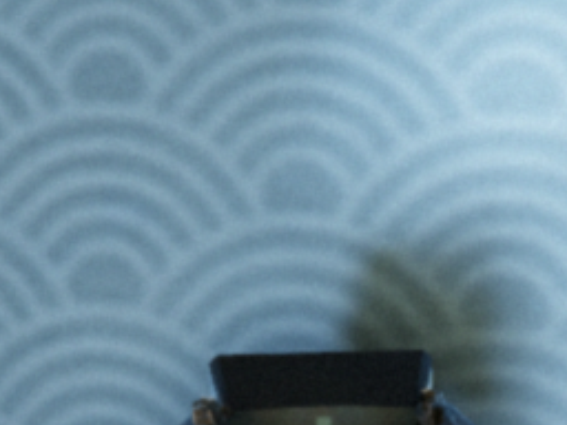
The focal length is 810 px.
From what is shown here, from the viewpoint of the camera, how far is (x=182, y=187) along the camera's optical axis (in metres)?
0.123

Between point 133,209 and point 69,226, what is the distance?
11mm

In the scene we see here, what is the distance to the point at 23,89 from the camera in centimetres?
12.5

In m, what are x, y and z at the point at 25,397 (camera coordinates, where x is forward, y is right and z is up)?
(0.131, -0.041, -0.029)

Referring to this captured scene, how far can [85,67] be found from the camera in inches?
4.84

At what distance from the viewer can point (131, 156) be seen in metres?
0.124

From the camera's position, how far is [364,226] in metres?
0.119

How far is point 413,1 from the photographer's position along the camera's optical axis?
0.375ft

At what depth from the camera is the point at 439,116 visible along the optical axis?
116 millimetres

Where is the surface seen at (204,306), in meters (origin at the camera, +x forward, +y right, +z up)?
(0.125, -0.012, -0.014)

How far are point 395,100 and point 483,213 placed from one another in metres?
0.021

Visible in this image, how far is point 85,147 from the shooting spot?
0.409ft

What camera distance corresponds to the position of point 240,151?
121mm

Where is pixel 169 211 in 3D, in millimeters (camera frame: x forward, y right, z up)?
(124, -17, 0)
